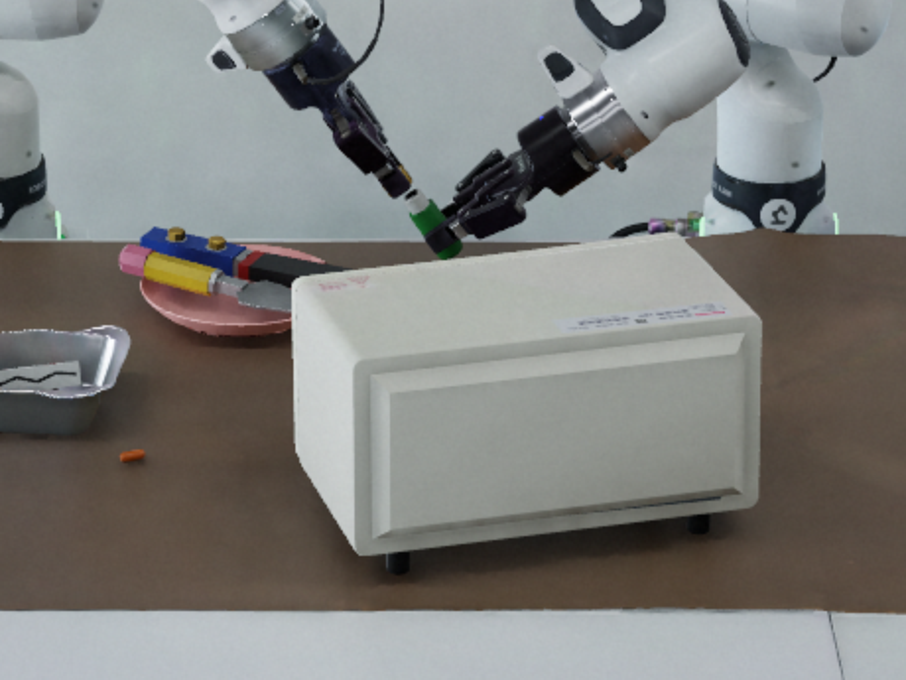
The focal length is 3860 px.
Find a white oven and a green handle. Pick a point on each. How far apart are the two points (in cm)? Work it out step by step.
White oven: pixel (511, 416), depth: about 322.7 cm
Green handle: pixel (424, 215), depth: about 366.6 cm
Gap in the image plane: about 18.2 cm
Depth gap = 366.6 - 322.7 = 43.9 cm
Straight-line distance = sqrt(gap in the image plane^2 + depth gap^2) = sqrt(18.2^2 + 43.9^2) = 47.5 cm
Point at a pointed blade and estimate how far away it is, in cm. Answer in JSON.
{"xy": [251, 294], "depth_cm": 373.5}
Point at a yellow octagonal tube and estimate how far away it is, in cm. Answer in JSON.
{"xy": [180, 271], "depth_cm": 375.7}
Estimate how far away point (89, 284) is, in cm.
384.6
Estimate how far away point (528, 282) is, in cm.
334.6
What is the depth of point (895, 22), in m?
4.52
